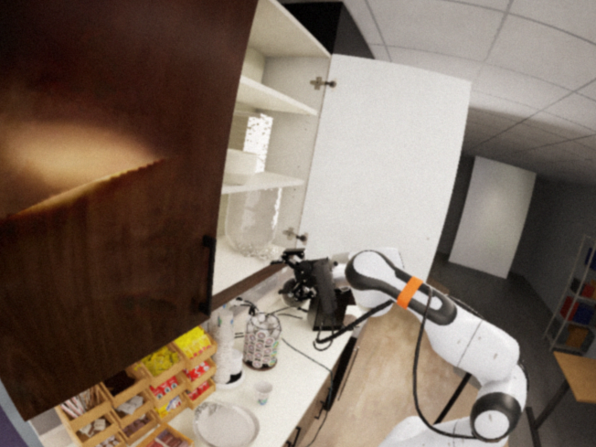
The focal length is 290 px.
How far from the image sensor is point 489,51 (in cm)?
110.3

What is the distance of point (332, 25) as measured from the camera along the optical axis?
105.6 cm

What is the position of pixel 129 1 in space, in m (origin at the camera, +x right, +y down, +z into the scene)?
(-0.265, -0.342, 0.309)

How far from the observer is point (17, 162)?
0.833 ft

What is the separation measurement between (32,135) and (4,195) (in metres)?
0.088

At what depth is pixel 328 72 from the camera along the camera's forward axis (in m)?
1.104

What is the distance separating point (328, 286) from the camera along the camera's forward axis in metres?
0.680

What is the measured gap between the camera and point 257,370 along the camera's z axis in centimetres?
136.1

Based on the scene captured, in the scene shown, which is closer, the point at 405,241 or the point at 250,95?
the point at 250,95

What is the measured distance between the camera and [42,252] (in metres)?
0.318

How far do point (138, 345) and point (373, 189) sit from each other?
0.967 m

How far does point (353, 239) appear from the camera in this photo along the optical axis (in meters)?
1.198

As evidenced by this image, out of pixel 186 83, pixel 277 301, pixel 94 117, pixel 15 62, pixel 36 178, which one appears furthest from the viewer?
pixel 277 301

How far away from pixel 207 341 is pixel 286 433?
516 millimetres

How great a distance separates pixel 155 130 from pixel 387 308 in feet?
2.022

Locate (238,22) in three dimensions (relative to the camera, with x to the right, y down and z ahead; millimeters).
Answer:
(-136, -450, 541)

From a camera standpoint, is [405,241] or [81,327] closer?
[81,327]
